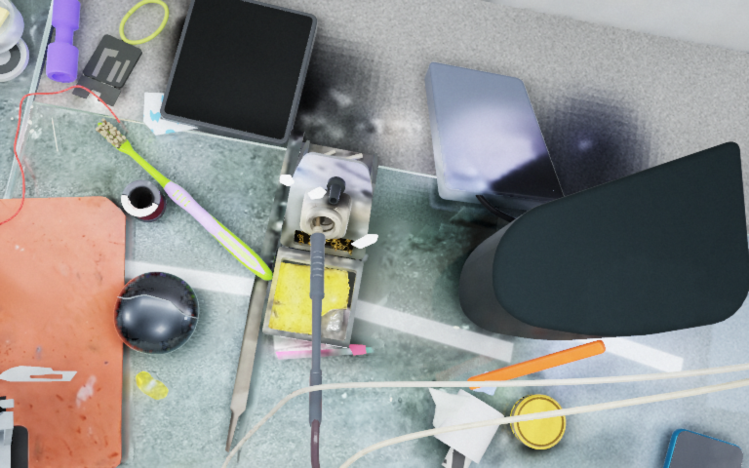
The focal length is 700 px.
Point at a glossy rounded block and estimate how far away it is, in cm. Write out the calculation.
Position in the image: (514, 155)
Opposite edges: (486, 71), (502, 206)
Span in pixels = sqrt((502 - 486)**2 + (206 - 71)**2) = 136 px
Real span ~ 12.1 cm
Distance from the camera = focal length * real span / span in pixels = 700 * 12.1 / 136 = 62.3 cm
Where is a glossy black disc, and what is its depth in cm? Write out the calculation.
Position in the image: (138, 298)
Opposite edges: (113, 312), (198, 312)
Span in pixels = 198 - 113 = 85 px
Real span ~ 6.6 cm
Distance from the camera = focal length * real span / span in pixels = 700 * 6.6 / 85 = 54.4 cm
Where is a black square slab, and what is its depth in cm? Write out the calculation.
Position in the image: (225, 61)
Opposite edges: (175, 53), (304, 84)
Span in pixels = sqrt((304 - 175)**2 + (84 - 53)**2) = 133 px
Real span ~ 11.4 cm
Distance from the camera = focal length * real span / span in pixels = 700 * 11.4 / 133 = 60.0 cm
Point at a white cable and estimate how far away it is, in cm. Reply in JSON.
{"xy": [531, 417], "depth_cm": 34.4}
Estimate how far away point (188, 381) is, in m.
0.577
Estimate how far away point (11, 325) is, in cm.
55.9
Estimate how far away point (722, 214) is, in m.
0.500
